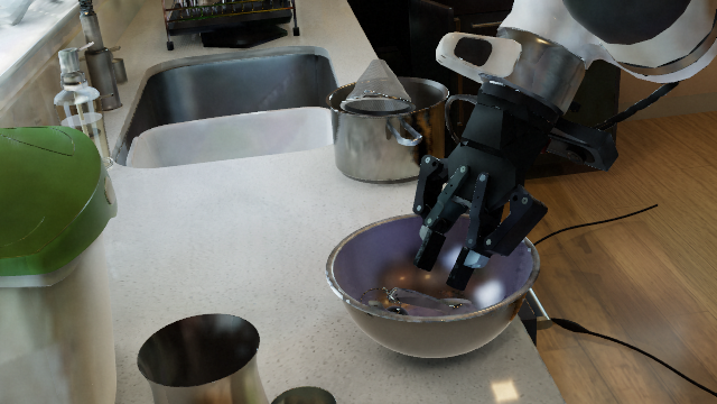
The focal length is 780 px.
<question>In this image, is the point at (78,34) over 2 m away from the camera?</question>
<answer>no</answer>
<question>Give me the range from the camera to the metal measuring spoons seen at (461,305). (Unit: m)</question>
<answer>0.738 m</answer>
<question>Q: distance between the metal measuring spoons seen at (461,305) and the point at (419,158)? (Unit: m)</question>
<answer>0.357 m</answer>
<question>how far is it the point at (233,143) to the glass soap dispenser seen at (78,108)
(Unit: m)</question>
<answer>0.419 m</answer>
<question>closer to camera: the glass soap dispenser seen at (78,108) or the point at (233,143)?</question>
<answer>the glass soap dispenser seen at (78,108)</answer>
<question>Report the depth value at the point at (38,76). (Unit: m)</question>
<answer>1.339 m</answer>
